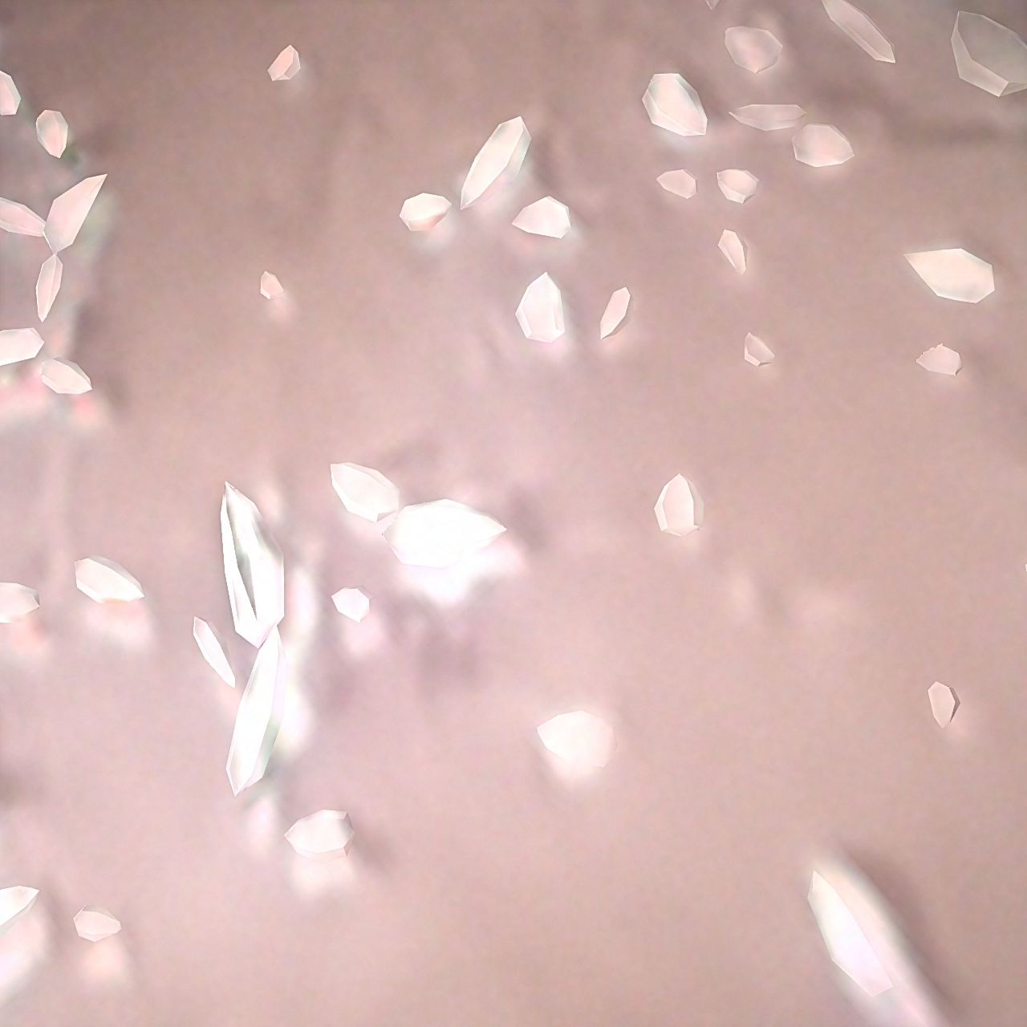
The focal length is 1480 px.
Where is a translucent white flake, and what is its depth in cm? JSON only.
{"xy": [257, 594], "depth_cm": 25.3}
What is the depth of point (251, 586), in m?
0.254
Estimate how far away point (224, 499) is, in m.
0.261
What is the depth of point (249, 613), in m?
0.253
